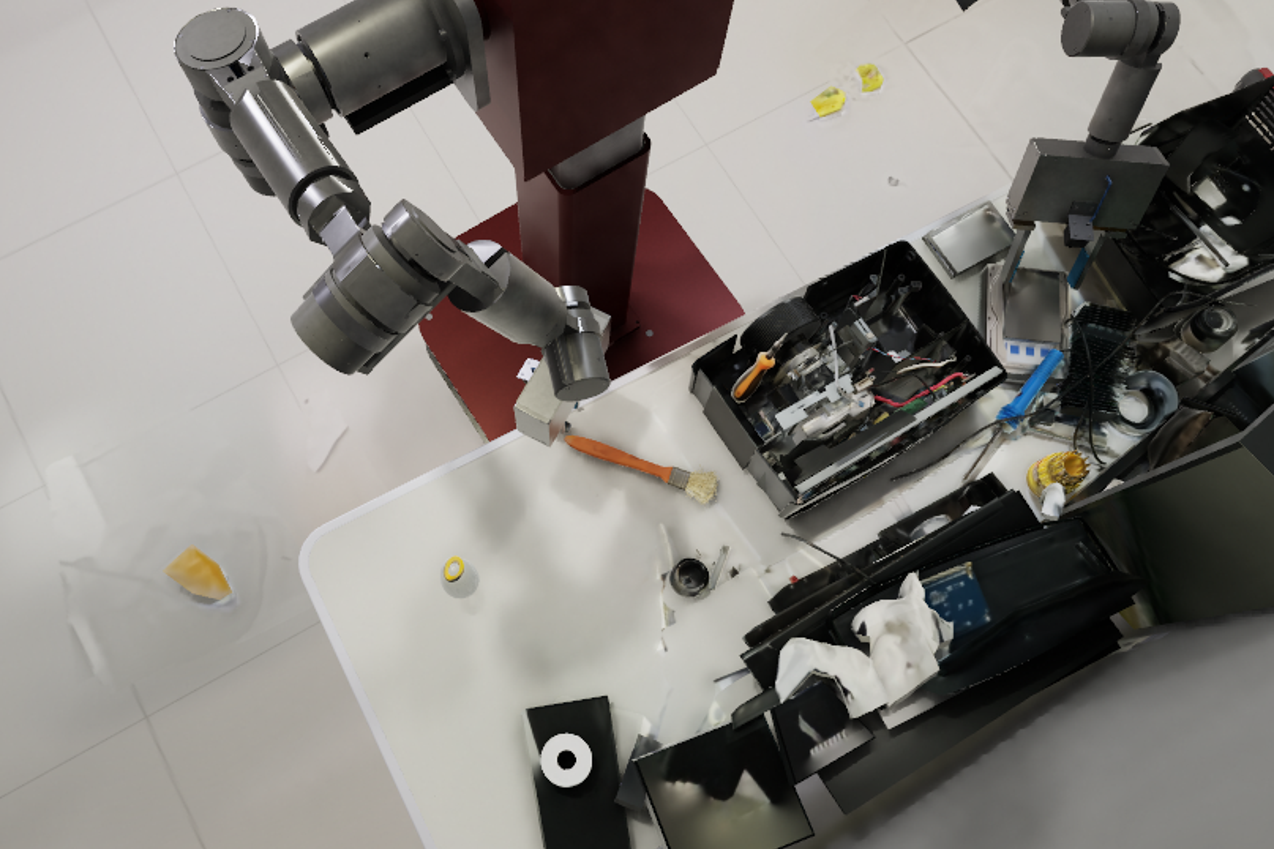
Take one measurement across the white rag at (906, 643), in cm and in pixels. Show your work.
Real size ~ 9.7 cm
Endpoints: (876, 603), (932, 678)
Size in pixels = sqrt((932 - 876)**2 + (678 - 603)**2) = 94 px
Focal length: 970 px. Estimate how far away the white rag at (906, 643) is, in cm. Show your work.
Depth = focal length * real size / size in pixels = 970 * 9.7 / 94 = 100.1 cm
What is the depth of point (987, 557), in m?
1.104
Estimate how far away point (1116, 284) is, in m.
1.254
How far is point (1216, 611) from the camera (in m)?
1.024
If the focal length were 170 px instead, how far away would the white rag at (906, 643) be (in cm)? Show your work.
Depth = focal length * real size / size in pixels = 170 * 9.7 / 94 = 17.5 cm
